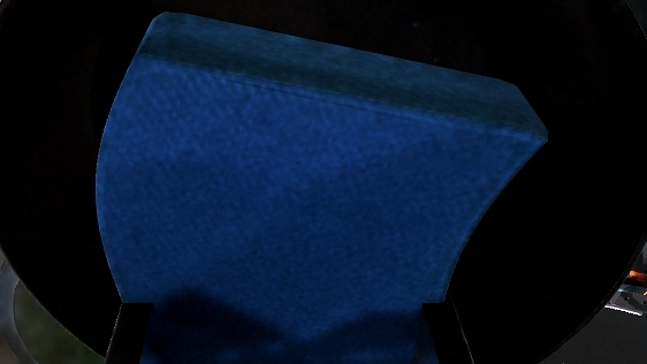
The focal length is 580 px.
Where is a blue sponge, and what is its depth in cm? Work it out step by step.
Location: (236, 204)
Edges: (96, 172), (462, 248)
Size in the image = √((462 - 96)² + (248 - 172)²) = 374 px
True size ≈ 6.2 cm
Depth = focal length × true size / size in the image = 580 × 6.2 / 374 = 9.6 cm
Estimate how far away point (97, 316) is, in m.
0.187
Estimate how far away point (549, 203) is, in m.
0.178
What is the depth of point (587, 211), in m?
0.163
